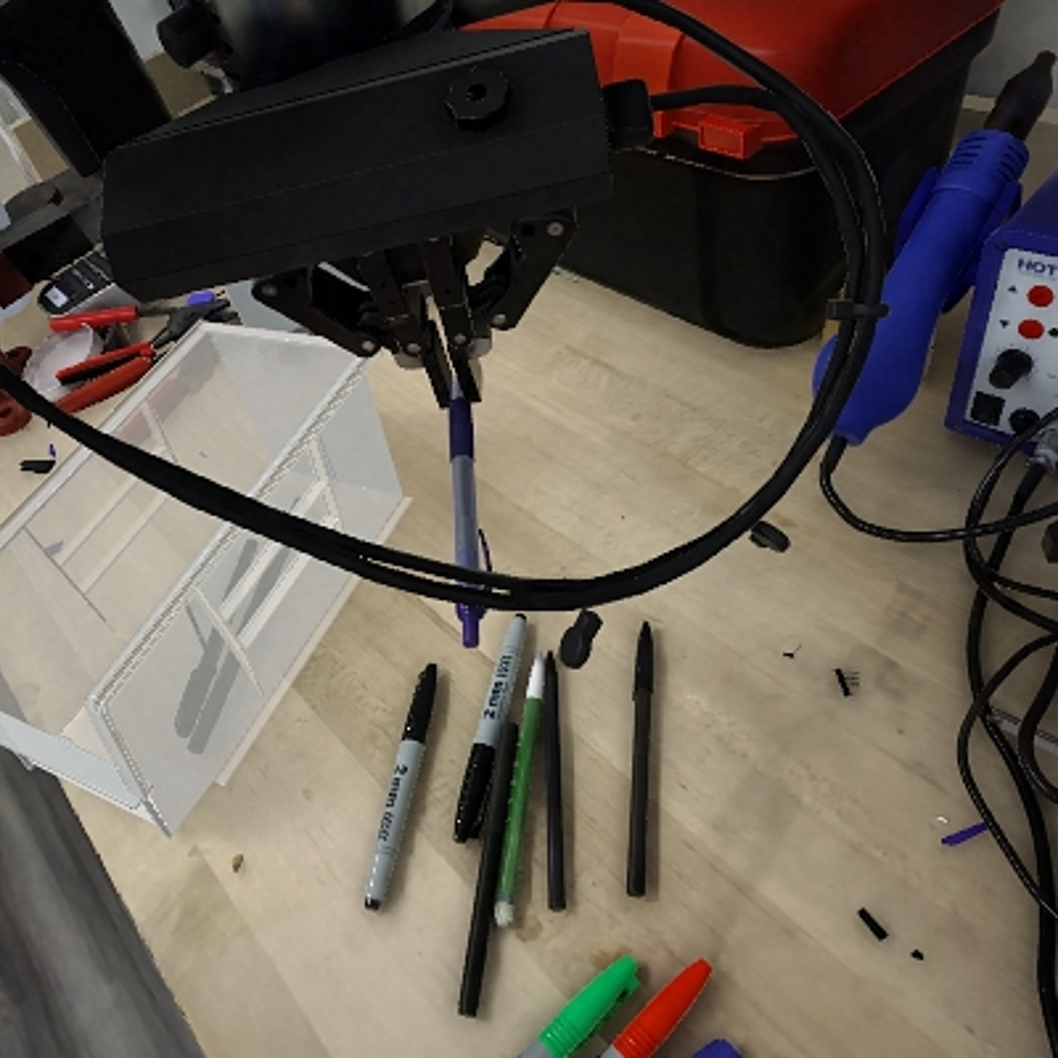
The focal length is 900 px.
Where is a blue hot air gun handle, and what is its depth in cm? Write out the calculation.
Location: (913, 321)
Endpoints: (849, 443), (1037, 53)
Size in pixels = √((1037 − 849)² + (443 − 53)²) = 433 px
Actual size ≈ 24.4 cm
Depth = focal length × actual size / size in pixels = 900 × 24.4 / 433 = 50.7 cm
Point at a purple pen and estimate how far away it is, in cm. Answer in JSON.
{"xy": [464, 509], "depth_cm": 37.1}
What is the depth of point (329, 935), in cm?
42.7
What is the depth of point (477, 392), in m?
0.404
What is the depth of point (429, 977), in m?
0.403
